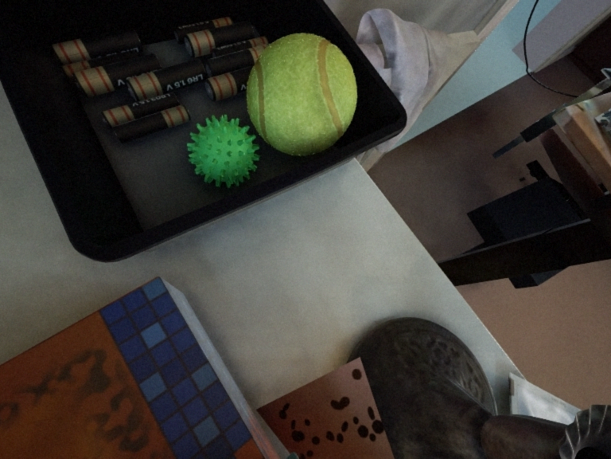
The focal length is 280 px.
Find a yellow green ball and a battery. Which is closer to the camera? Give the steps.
Yellow green ball: at (313, 112), depth ~ 14.1 cm
Battery: at (166, 76), depth ~ 17.6 cm
Comparison: 14.1 < 17.6
Closer: yellow green ball
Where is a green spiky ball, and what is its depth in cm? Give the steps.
Position in the image: (235, 149)
Endpoints: (194, 170), (248, 135)
Span in the image = sqrt((248 - 194)**2 + (170 - 135)**2) = 64 px
Actual span ~ 3.5 cm
Distance from the camera = focal length * actual span / span in the image = 280 * 3.5 / 64 = 15.3 cm
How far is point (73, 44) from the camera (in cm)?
16.9
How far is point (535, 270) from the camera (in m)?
0.808
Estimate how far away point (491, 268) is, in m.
0.933
